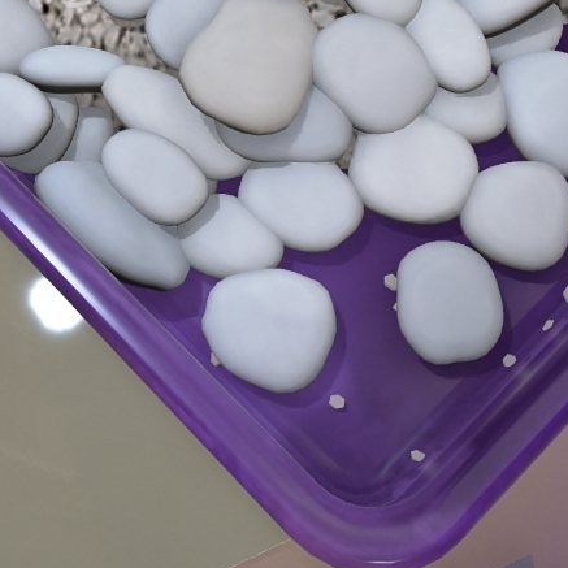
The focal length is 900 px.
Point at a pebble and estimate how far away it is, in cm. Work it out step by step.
Position in the image: (434, 167)
Endpoints: (355, 144), (470, 194)
Apparent size = sqrt((470 - 355)^2 + (194 - 144)^2) = 125 px
Real size ≈ 3.1 cm
Distance from the camera = focal length * real size / apparent size = 900 * 3.1 / 125 = 22.3 cm
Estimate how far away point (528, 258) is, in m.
0.211
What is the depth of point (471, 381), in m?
0.211
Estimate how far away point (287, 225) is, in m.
0.219
